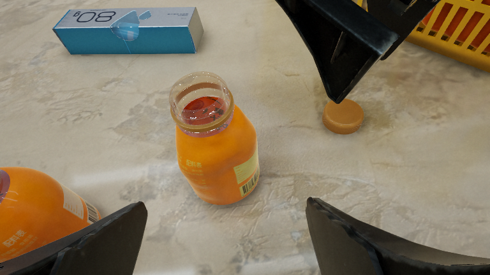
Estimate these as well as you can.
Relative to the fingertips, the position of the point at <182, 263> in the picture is lower.
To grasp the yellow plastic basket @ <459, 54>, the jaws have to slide right.
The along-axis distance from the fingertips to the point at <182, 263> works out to 1.3 cm.
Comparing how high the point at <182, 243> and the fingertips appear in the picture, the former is lower.
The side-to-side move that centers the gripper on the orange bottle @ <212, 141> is 0.8 cm to the left.
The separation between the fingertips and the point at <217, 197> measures 8.9 cm.
